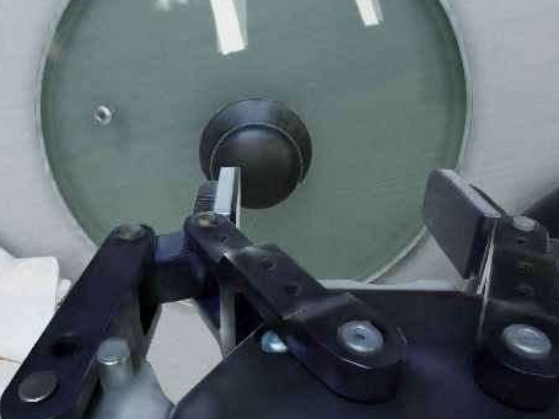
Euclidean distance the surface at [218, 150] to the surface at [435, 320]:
14.5cm
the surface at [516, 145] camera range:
28.3cm
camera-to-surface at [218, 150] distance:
21.2cm
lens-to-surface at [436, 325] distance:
8.9cm
